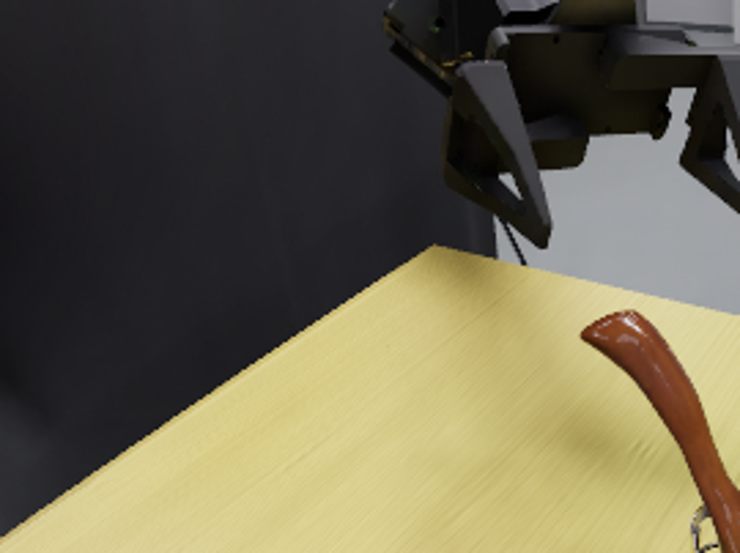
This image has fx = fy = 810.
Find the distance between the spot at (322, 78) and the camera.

about 52.3 inches

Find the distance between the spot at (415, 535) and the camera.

about 18.4 inches

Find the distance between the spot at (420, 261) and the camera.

about 31.1 inches

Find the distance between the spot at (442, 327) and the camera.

about 26.5 inches

